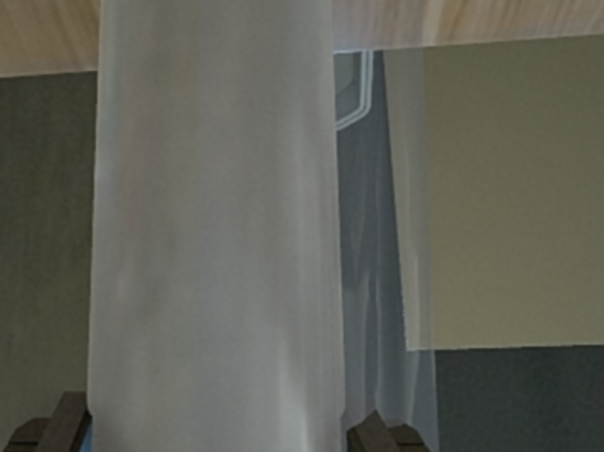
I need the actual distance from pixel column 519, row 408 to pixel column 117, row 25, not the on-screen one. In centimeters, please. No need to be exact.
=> 155 cm
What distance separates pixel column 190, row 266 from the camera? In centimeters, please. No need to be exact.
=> 13 cm
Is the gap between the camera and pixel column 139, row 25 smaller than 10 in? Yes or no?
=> Yes
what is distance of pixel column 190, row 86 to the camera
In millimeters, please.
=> 137 mm
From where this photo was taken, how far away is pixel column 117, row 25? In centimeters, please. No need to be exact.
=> 15 cm
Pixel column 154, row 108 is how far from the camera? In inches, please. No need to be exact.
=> 5 in
